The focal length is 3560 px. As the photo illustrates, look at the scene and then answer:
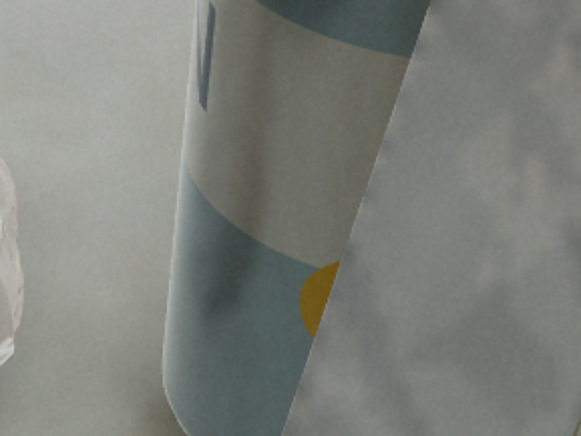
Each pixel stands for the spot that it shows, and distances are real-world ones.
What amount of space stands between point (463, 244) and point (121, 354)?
27.7 centimetres

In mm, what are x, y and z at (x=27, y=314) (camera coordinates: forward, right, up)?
(560, -41, -15)

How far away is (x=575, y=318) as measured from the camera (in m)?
0.270

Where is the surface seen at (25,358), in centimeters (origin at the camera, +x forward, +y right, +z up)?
(55.1, -4.1, -2.2)

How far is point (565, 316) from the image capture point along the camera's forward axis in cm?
27.1

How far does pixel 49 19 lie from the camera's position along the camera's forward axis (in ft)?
2.083

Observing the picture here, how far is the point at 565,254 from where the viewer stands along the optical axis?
270 millimetres

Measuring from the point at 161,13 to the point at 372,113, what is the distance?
0.171 metres

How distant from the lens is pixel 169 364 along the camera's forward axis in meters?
0.527

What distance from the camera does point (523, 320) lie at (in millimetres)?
275

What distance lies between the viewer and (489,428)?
0.914 ft

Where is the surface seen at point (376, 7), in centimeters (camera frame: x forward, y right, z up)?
(46.5, 1.1, 2.7)

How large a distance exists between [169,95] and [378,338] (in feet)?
1.082

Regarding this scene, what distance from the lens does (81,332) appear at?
21.96 inches

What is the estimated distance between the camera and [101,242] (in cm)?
57.9
